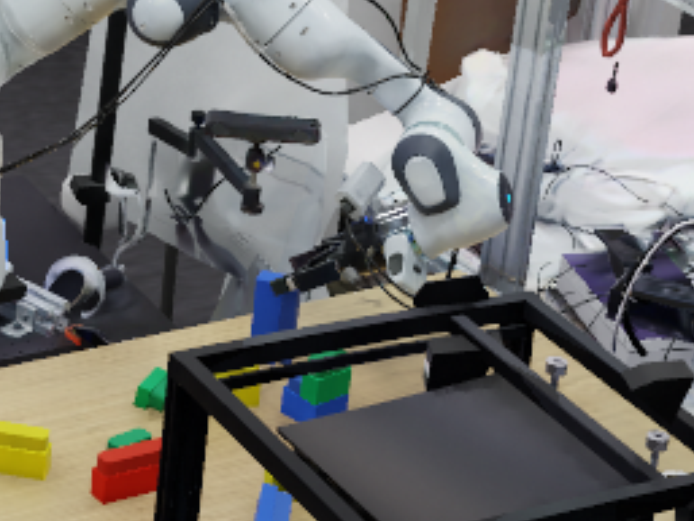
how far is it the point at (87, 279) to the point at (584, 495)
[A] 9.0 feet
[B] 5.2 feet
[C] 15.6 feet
[B] 5.2 feet
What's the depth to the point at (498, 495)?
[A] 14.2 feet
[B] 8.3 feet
[B] 8.3 feet
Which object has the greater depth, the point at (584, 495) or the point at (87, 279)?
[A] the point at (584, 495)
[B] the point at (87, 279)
[B] the point at (87, 279)
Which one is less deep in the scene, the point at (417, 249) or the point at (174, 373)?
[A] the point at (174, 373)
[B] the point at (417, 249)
[A] the point at (174, 373)
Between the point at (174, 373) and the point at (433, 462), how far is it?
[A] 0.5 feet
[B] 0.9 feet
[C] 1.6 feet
[B] 0.9 feet
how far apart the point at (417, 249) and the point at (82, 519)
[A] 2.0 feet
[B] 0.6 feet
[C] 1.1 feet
[A] 2.0 feet
